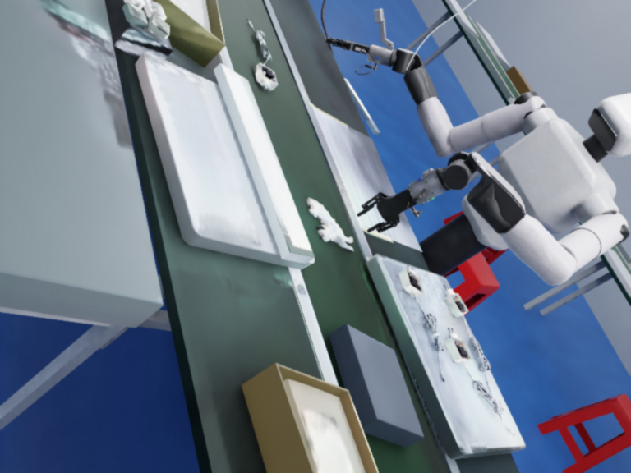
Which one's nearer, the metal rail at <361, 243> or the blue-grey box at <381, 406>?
blue-grey box
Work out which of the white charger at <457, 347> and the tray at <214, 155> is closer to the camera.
tray
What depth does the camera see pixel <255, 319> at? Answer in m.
1.18
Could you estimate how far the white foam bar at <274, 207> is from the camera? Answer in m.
1.33
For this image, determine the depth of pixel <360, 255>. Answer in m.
1.65
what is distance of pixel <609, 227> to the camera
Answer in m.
1.65
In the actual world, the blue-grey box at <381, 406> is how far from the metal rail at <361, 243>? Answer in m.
0.54
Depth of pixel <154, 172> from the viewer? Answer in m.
1.20
